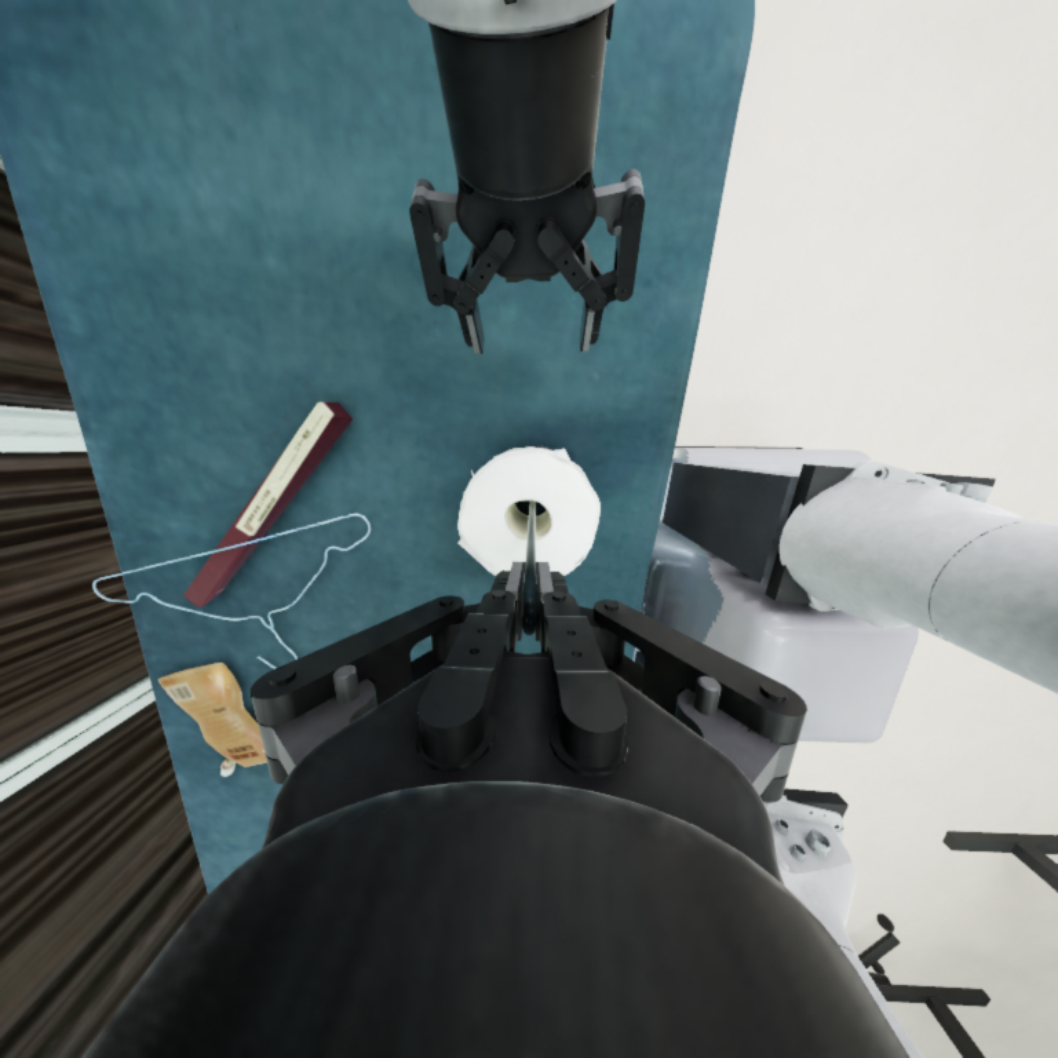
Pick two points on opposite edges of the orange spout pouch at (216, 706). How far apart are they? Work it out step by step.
Actual size ≈ 18.5 cm
Endpoints: (189, 669), (258, 764)
Size in pixels = √((258 − 189)² + (764 − 669)²) = 117 px
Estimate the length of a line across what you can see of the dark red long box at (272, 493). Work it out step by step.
Actual size ≈ 21.9 cm
Endpoints: (234, 545), (340, 404)
Size in pixels = √((340 − 234)² + (545 − 404)²) = 176 px
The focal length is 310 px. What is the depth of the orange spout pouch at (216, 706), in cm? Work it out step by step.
Distance from the camera = focal length × actual size ÷ size in pixels = 310 × 18.5 ÷ 117 = 49.0 cm
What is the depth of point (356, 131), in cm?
30.4
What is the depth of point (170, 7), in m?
0.286
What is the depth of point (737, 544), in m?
0.465
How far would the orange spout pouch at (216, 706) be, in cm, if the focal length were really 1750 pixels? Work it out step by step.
Distance from the camera = focal length × actual size ÷ size in pixels = 1750 × 18.5 ÷ 117 = 276.7 cm
